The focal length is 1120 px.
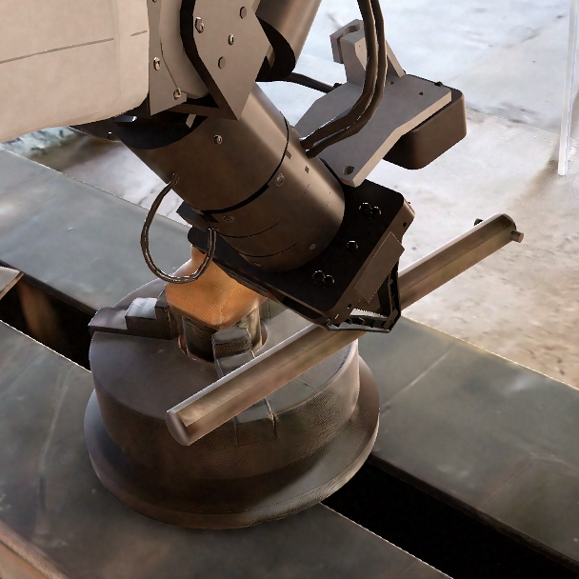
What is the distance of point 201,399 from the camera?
20.88 inches

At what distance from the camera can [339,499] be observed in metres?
0.94

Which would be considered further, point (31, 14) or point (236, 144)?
point (236, 144)

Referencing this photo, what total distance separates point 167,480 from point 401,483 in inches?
8.97

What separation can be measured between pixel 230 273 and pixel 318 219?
6.7 cm

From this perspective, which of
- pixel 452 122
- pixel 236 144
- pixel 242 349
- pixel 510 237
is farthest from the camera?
pixel 242 349

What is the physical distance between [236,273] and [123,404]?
197 mm

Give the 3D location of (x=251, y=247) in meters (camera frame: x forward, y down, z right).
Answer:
(0.500, -0.019, -0.017)

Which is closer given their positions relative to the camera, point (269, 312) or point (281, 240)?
point (281, 240)

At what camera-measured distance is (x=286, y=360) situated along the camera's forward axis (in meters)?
0.56

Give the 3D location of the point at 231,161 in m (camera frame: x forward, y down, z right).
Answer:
(0.452, -0.052, -0.023)

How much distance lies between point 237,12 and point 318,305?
14.7cm

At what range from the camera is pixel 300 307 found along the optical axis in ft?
1.73

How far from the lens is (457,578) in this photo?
2.875 feet

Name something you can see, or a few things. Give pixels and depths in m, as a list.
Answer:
- long metal bar [300, 348]: 0.562 m

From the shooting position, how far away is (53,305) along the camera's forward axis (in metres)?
1.13

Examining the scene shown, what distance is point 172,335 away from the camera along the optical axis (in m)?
0.75

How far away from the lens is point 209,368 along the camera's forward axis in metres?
0.72
